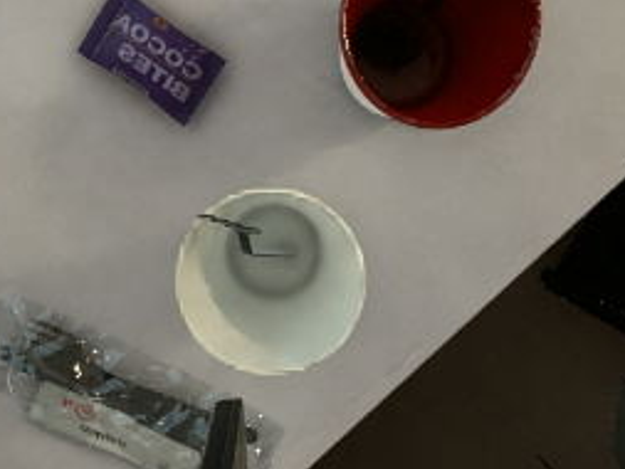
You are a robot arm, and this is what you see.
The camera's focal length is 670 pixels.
(1) For this image, is the black spoon at pixel (391, 48) less than 77 cm away from the camera? (yes/no)
Solution: Yes.
(2) Say the depth of the spot at (8, 457).
Solution: 41.9 cm.
(3) Find the real distance, not the image one, between the purple wrapped candy at pixel (137, 25) and the spot at (132, 149).
Solution: 6.7 cm.
